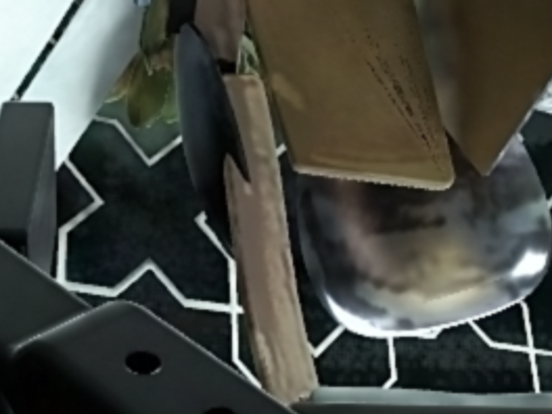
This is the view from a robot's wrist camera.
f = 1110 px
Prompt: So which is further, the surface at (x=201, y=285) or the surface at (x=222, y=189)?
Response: The surface at (x=201, y=285)

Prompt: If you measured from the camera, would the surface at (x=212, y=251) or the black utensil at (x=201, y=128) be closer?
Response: The black utensil at (x=201, y=128)

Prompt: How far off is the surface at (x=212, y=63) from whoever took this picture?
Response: Roughly 38.1 cm

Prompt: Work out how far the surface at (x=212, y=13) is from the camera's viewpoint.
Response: Roughly 39.6 cm

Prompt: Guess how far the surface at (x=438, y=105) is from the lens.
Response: Roughly 31.7 cm

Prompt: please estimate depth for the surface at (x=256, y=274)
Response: Roughly 37.3 cm

